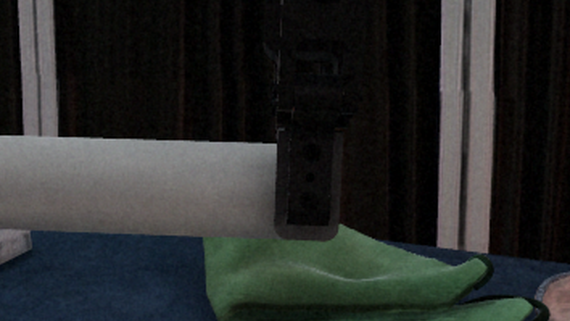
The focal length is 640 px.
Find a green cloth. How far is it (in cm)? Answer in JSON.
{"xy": [390, 286], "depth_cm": 35.7}
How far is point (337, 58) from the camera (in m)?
0.209
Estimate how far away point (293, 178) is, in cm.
20.9
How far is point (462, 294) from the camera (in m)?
0.341
